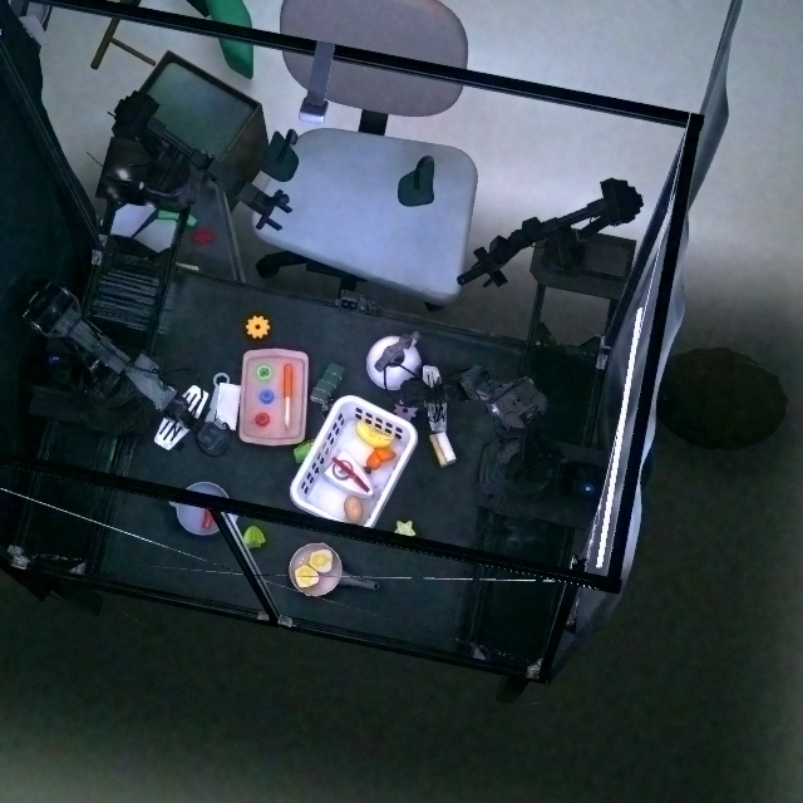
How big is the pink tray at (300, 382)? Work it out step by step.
Real size ≈ 22.6 cm
Opposite edges: (271, 445), (275, 348)
Size in pixels = sqrt((275 - 271)^2 + (445 - 348)^2) = 97 px
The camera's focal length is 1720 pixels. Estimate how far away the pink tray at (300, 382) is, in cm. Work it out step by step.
Distance = focal length * real size / size in pixels = 1720 * 22.6 / 97 = 400.7 cm
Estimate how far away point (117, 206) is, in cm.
404.0
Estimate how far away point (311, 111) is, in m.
2.733
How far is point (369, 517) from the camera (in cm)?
379.0
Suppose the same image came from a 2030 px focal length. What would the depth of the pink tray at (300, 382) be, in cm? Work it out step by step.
Distance = focal length * real size / size in pixels = 2030 * 22.6 / 97 = 473.0 cm
